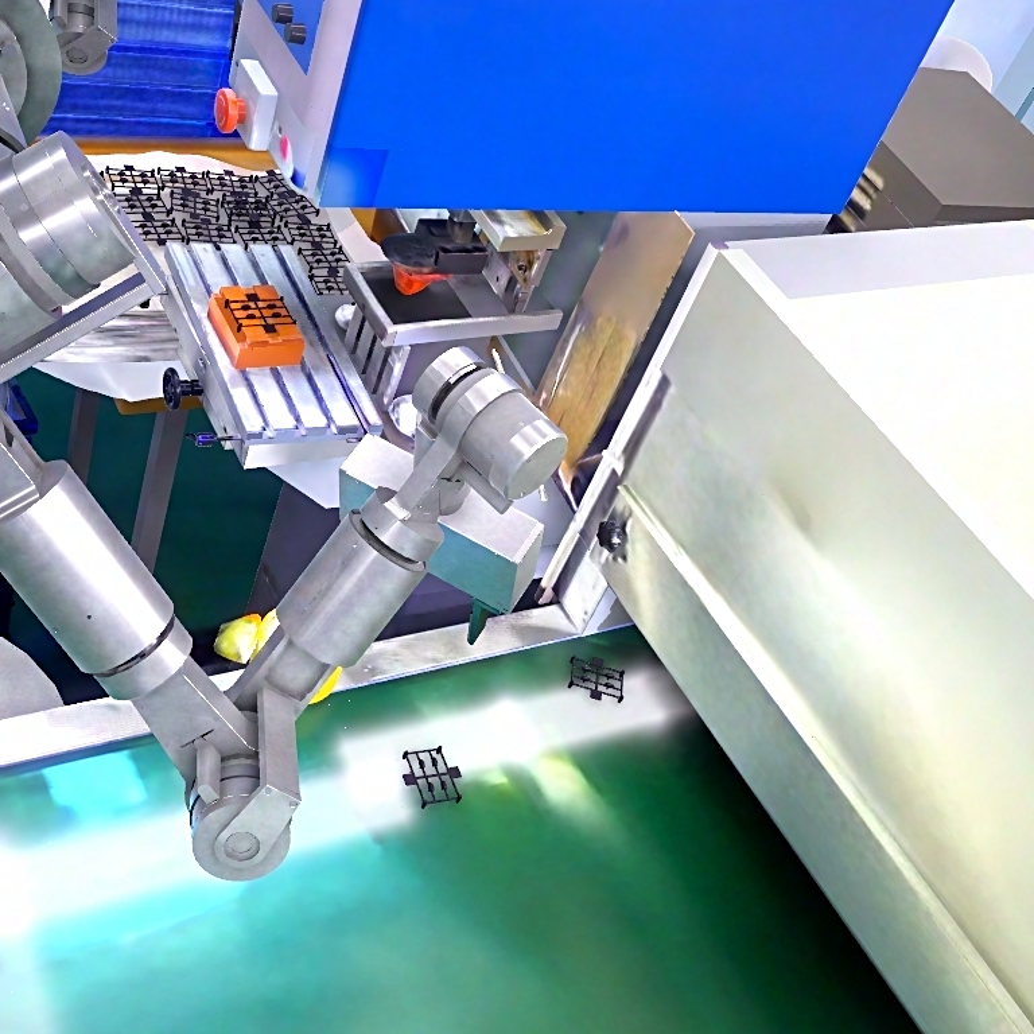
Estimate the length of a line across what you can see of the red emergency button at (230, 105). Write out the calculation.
Real size ≈ 3.8 cm
Opposite edges: (230, 88), (230, 133)
Apparent size = 133 − 88 = 45 px
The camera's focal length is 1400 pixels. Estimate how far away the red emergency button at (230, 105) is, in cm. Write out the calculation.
Depth = focal length × real size / apparent size = 1400 × 3.8 / 45 = 118.2 cm
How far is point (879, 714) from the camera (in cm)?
127.5
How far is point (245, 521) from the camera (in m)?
2.615
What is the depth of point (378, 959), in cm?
126.9
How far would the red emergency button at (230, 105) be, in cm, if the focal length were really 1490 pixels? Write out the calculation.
Depth = focal length × real size / apparent size = 1490 × 3.8 / 45 = 125.8 cm
